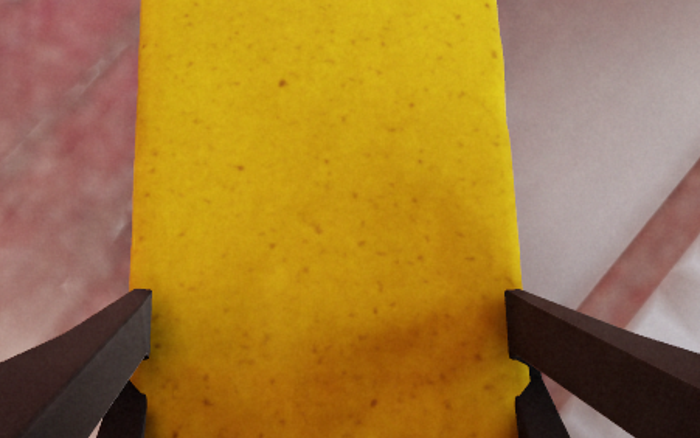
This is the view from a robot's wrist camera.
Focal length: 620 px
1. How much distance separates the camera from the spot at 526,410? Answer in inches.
4.3in
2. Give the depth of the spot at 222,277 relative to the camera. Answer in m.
0.108m
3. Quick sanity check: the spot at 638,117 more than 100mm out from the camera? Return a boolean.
true
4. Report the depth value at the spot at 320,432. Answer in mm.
103mm
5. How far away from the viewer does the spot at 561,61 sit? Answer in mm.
219mm
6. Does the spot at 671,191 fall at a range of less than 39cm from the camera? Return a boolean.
true
